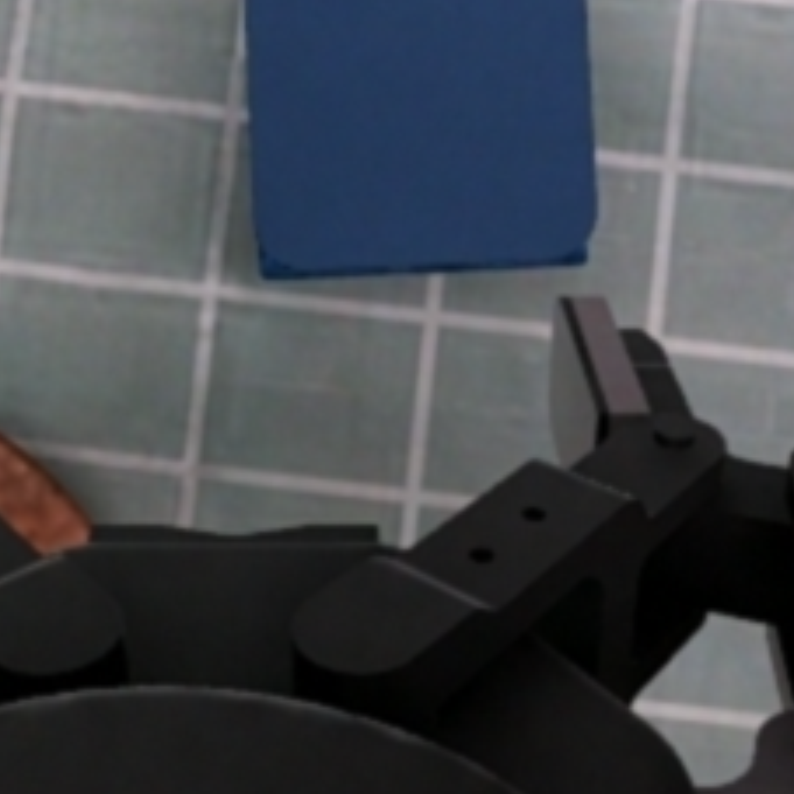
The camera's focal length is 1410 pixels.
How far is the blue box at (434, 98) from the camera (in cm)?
25.1
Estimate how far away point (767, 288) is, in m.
0.305
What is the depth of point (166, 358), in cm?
30.6
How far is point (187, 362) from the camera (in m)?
0.306
